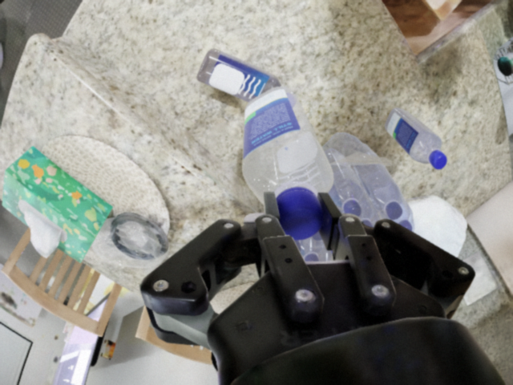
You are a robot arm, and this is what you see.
How far do you have to raise or lower the gripper, in its own frame, to point straight at the green tissue box near [81, 211]? No need to be exact.
Answer:
12 centimeters down
What's the planar correction from the current tool axis to the bottle near [293, 143]? No need to be exact.
Answer:
0 centimeters to the left, then 4 centimeters up
Which one's closer to the fingers, the woven placemat near [90, 172] or the water bottle near [244, 81]?
Answer:
the water bottle
Find the left/right offset of the green tissue box near [81, 211] relative to the tips of the gripper. No need to be exact.
Answer:
36 centimeters to the left
From the tips of the fingers, how far forward along the approach axis is the green tissue box near [81, 211]? No need to be exact.
Answer:
23 centimeters
